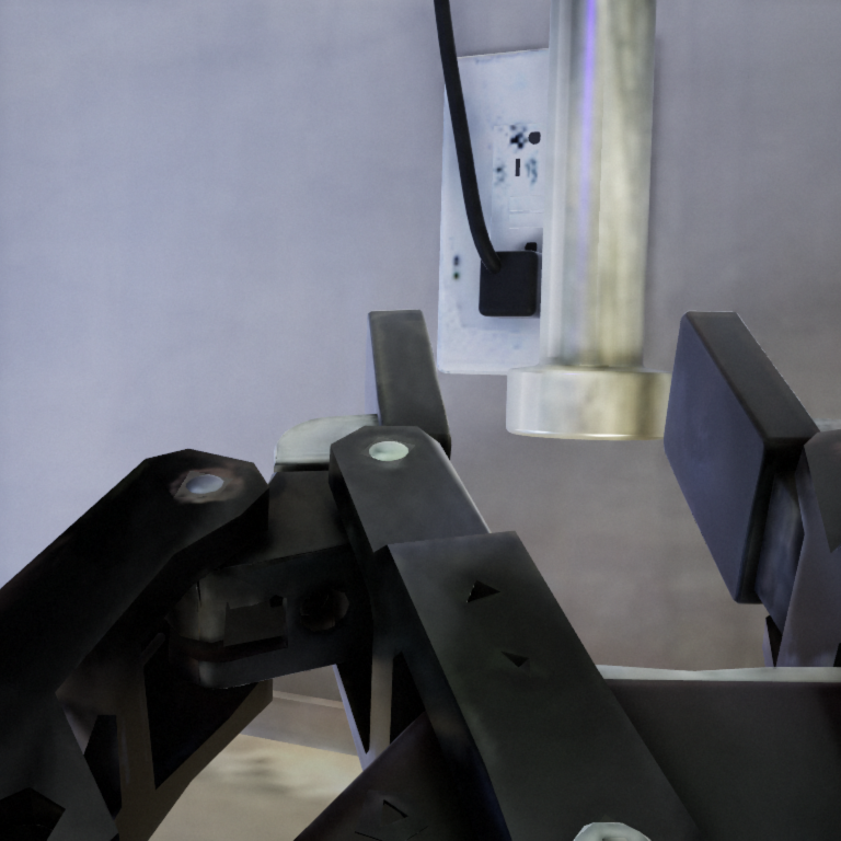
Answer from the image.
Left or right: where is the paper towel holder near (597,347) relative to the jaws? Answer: right
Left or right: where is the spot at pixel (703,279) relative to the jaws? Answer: right
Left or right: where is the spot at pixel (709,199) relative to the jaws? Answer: right
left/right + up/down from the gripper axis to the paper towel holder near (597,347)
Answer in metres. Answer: 0.026 right and 0.034 down
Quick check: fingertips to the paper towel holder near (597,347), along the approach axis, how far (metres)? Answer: 0.081
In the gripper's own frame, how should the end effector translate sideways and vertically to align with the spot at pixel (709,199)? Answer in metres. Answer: 0.106 right and 0.067 down
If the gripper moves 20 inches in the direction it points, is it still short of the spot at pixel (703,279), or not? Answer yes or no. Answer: no
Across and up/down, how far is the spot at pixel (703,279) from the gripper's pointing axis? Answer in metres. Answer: 0.105 right and 0.092 down
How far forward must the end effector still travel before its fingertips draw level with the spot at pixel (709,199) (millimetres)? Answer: 277
